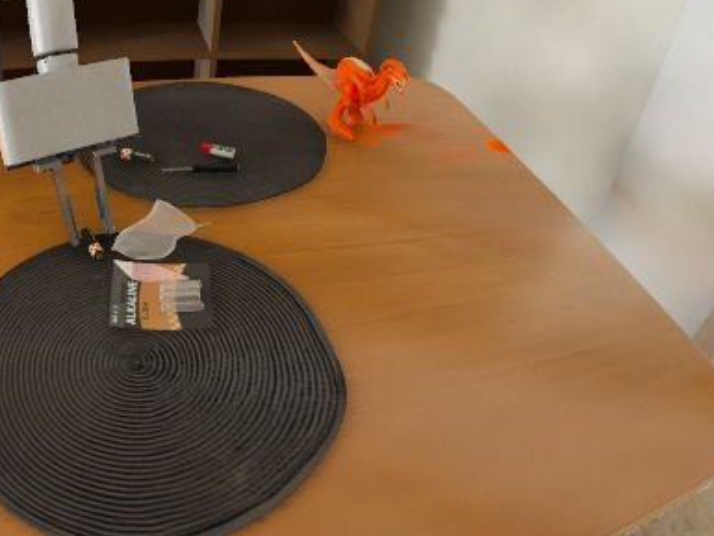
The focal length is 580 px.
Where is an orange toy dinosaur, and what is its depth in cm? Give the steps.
Position in the image: (355, 78)
Endpoints: (338, 135), (352, 57)
Size in pixels = sqrt((352 - 338)^2 + (135 - 57)^2) = 79 px
Actual size ≈ 12.8 cm
Distance = focal length * actual size / size in pixels = 580 * 12.8 / 79 = 94.0 cm
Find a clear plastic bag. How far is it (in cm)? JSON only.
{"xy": [132, 243], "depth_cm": 61.0}
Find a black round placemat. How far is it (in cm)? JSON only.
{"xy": [173, 468], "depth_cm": 41.9}
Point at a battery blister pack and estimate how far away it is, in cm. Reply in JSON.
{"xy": [182, 299], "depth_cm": 56.6}
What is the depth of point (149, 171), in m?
0.747
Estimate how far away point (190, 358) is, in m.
0.516
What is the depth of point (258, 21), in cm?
227.4
